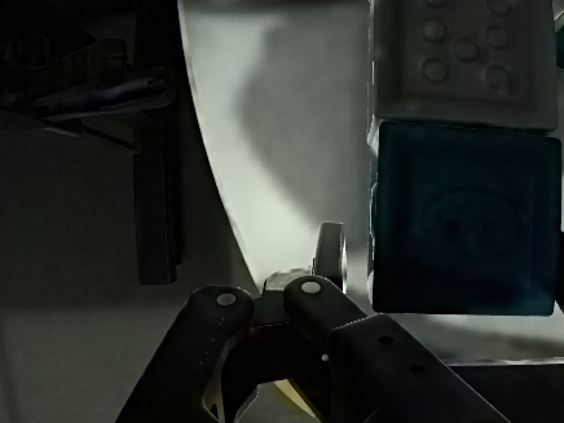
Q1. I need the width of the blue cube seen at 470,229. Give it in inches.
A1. Best guess: 2.3 in.

